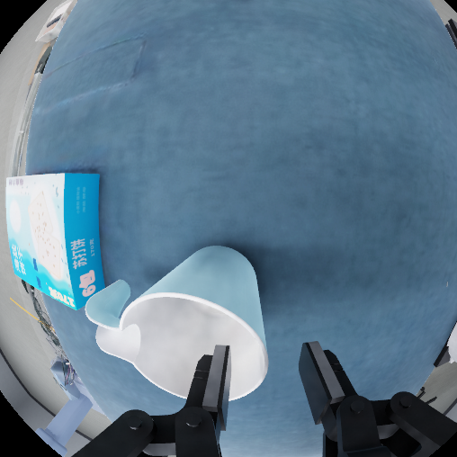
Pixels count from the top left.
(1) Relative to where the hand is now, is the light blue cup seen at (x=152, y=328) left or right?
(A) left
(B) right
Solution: A
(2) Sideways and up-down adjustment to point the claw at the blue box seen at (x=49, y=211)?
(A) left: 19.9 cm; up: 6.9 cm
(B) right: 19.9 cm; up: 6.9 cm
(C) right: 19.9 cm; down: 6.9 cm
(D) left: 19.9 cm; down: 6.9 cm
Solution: A
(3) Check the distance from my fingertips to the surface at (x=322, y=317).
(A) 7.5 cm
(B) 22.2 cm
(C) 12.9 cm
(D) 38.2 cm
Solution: C
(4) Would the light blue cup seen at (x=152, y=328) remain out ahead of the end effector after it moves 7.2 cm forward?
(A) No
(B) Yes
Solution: A
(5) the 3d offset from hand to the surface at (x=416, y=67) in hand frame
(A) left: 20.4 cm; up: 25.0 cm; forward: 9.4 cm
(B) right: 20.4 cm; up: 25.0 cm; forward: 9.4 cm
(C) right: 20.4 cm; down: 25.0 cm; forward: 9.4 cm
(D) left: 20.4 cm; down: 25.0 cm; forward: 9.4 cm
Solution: B
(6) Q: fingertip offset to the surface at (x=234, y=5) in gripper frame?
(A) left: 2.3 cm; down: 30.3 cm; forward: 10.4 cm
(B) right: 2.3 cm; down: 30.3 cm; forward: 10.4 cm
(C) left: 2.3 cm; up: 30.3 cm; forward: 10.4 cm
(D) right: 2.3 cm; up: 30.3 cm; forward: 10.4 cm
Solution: C
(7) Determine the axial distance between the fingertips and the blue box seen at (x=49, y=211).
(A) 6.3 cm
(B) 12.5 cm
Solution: A
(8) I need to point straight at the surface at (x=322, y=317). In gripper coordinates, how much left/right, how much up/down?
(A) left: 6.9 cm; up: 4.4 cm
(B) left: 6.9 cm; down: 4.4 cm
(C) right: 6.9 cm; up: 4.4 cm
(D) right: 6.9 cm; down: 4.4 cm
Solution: D
